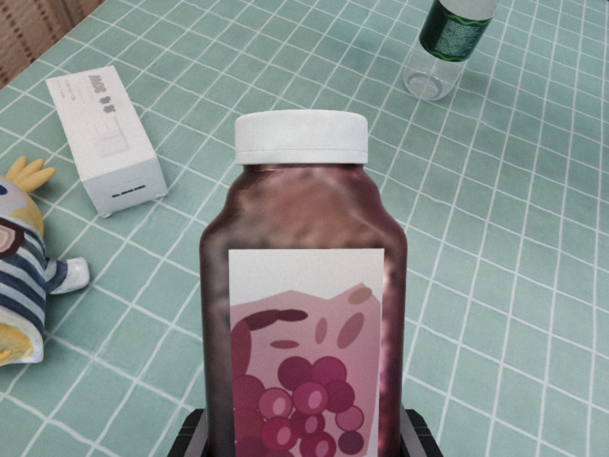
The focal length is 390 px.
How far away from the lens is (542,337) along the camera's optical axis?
14.12 inches

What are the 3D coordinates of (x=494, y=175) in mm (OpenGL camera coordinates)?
(218, 60, -449)

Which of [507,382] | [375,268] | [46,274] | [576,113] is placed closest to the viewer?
[375,268]

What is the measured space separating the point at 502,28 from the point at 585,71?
0.136 m

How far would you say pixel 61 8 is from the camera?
0.668 meters

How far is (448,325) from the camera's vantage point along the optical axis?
35.3 cm

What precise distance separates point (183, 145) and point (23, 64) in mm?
418

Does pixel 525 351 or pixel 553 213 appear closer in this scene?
pixel 525 351

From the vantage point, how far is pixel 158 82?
0.449 m

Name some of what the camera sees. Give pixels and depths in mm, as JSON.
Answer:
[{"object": "white box", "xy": [129, 172], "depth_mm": 330}, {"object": "clear water bottle", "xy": [447, 33], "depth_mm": 414}]

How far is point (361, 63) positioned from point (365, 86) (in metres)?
0.044

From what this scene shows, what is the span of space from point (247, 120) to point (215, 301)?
51mm

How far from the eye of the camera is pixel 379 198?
0.114m

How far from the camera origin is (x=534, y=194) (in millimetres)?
443

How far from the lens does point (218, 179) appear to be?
0.397 metres

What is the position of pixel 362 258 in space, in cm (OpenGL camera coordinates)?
(1.6, -0.8, -10.6)

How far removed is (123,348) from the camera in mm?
308
